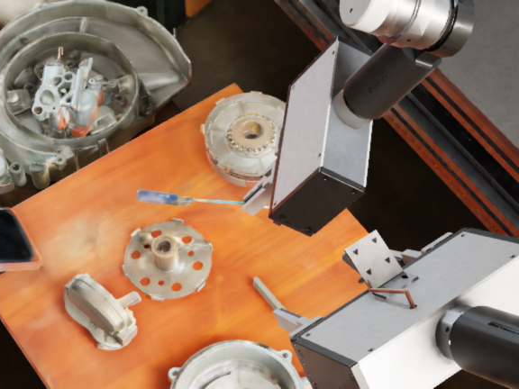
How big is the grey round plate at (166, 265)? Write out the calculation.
Physical size ≈ 9.1 cm
Edges: (124, 272), (212, 247)
Apparent size = √((212 − 124)² + (272 − 247)²) = 91 px
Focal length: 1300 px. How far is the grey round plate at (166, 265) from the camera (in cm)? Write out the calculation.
Distance from the camera = focal length × physical size / apparent size = 1300 × 9.1 / 91 = 130.0 cm
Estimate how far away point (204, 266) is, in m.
1.29
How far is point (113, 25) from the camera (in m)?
1.54
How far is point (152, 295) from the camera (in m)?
1.27
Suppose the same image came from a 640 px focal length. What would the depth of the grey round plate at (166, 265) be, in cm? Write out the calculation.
Distance from the camera = focal length × physical size / apparent size = 640 × 9.1 / 91 = 64.0 cm
